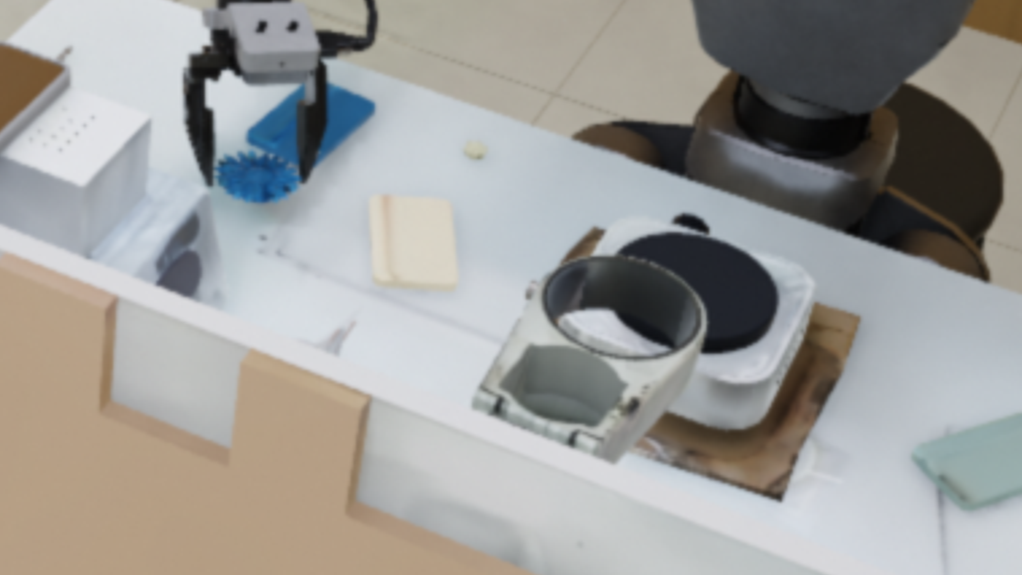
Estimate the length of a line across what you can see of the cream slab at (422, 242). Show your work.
True size ≈ 5.7 cm
Edge pixels: (370, 242), (455, 242)
Size in pixels = 455 - 370 = 85 px
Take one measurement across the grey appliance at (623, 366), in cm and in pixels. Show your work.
True size ≈ 9.0 cm
Edge pixels: (520, 315), (679, 394)
Size in pixels = √((679 - 520)² + (394 - 315)²) = 178 px
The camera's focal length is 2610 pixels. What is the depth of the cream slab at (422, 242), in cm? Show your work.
Distance = focal length · true size / size in pixels = 2610 · 5.7 / 85 = 175.0 cm
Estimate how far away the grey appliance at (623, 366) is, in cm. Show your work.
Distance = focal length · true size / size in pixels = 2610 · 9.0 / 178 = 132.0 cm
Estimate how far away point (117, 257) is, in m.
1.560
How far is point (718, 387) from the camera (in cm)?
155.4
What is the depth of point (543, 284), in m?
1.355
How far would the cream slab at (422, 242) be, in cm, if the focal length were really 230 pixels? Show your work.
Distance = focal length · true size / size in pixels = 230 · 5.7 / 85 = 15.4 cm
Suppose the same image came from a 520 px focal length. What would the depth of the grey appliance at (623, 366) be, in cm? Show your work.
Distance = focal length · true size / size in pixels = 520 · 9.0 / 178 = 26.3 cm
